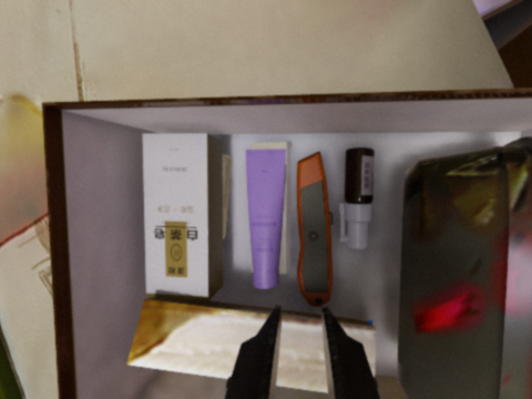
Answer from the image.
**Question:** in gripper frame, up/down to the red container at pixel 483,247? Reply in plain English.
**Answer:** Should be 3.2 cm up.

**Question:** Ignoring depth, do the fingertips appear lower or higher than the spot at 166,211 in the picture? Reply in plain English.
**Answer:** The fingertips are lower in the picture.

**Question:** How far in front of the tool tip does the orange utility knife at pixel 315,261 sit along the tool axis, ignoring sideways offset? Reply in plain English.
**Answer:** Approximately 9.6 cm.

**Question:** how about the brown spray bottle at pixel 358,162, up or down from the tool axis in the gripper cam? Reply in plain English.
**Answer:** Camera frame says up.

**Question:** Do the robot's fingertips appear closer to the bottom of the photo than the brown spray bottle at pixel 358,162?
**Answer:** Yes.

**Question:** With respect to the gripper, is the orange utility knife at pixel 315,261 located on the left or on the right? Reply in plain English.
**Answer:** Looks like right.

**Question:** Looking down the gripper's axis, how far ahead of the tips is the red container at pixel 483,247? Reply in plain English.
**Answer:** Approx. 1.3 cm.

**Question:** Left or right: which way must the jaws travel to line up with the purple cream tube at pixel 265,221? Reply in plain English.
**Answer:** Pretty sure it's left.

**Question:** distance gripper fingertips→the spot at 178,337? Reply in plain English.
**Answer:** The gap is 11.7 cm.

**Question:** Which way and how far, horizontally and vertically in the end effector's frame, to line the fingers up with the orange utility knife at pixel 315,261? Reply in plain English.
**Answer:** It's 1.3 cm right and 1.5 cm down in the gripper's frame.

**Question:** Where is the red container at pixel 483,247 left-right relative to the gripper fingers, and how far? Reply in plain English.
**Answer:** From here, 10.4 cm right.

